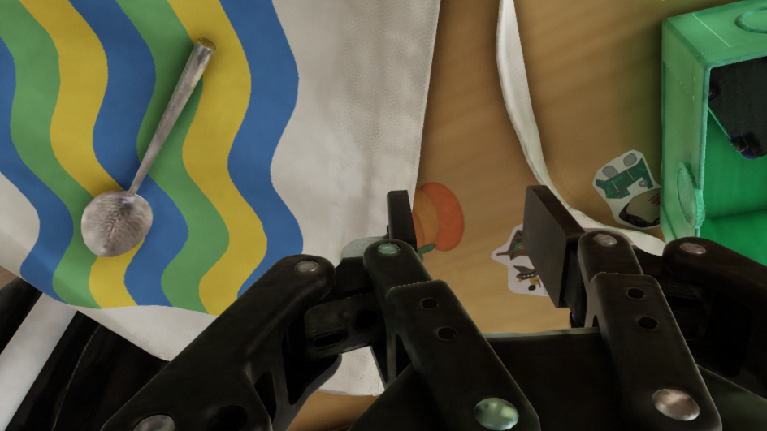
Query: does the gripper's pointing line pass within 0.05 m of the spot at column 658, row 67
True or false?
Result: False
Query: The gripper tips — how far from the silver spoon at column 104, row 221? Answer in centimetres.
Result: 24.1 cm from the fingertips.
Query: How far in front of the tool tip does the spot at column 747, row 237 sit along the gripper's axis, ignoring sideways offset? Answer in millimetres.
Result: Roughly 95 mm ahead of the tips.
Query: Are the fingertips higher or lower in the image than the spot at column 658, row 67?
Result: In the image, the fingertips appear lower than the spot at column 658, row 67.
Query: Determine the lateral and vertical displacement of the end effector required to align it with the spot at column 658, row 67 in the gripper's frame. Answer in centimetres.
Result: You'd move 10.6 cm right and 2.8 cm up.
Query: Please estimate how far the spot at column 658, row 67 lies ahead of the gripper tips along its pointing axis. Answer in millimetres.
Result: 97 mm in the pointing direction.
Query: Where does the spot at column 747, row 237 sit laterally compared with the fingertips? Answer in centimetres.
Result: It's 17.2 cm right.
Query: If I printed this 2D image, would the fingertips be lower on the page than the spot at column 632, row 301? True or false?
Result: False.
